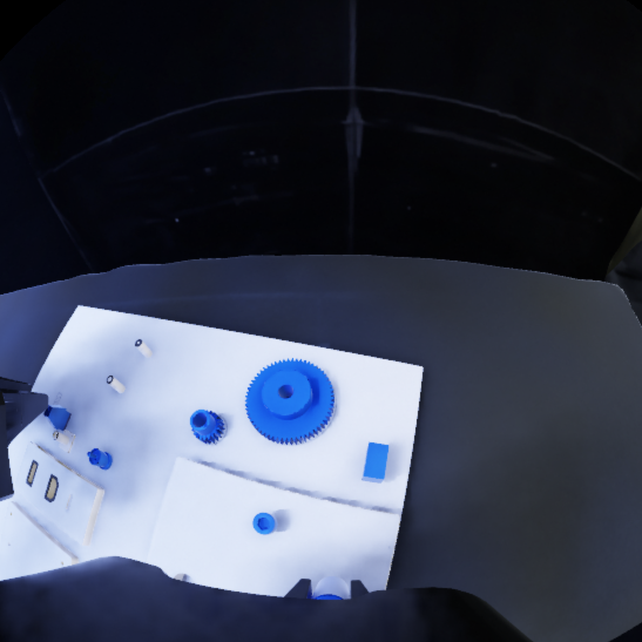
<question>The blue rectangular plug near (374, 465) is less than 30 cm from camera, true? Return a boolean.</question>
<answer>True</answer>
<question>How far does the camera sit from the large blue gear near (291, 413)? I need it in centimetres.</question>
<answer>19.4 cm</answer>
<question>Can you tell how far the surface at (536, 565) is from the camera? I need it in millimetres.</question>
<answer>134 mm</answer>
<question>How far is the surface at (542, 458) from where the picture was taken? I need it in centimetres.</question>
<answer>18.1 cm</answer>
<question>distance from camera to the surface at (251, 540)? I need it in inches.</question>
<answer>6.0 in</answer>
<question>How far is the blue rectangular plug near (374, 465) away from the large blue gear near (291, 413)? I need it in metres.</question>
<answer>0.062 m</answer>
